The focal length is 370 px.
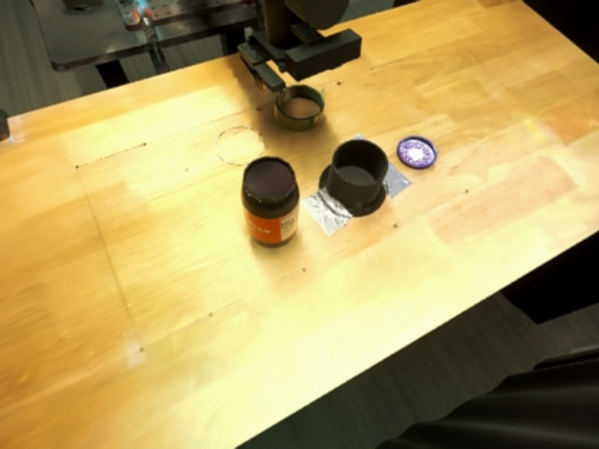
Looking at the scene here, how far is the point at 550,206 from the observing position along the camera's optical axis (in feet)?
1.85

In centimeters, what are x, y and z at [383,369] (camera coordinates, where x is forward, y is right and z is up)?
(125.3, 29.3, -50.3)

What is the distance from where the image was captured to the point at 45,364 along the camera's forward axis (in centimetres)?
43.9

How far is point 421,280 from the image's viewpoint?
1.642ft

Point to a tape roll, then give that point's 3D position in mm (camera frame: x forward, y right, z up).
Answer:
[306, 124], at (603, 12, 165)

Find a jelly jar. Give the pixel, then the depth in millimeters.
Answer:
(270, 195), 413 millimeters

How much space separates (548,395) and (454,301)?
57.5cm

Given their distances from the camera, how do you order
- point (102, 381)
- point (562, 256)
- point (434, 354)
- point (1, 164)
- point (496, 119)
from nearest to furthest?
point (102, 381), point (1, 164), point (496, 119), point (562, 256), point (434, 354)

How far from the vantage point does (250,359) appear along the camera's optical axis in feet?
1.47

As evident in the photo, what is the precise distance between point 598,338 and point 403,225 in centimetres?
130.8

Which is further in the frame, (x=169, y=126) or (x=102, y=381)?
(x=169, y=126)

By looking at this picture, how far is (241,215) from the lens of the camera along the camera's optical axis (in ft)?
1.77

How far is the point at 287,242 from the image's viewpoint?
50.7 centimetres

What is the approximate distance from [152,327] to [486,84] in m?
0.71

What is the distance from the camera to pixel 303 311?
0.48 meters

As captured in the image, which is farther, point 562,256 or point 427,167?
point 562,256

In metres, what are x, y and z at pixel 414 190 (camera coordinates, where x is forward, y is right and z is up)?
(0.569, 0.182, 0.054)

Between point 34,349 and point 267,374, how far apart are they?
27.8 centimetres

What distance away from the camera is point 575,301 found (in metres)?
1.12
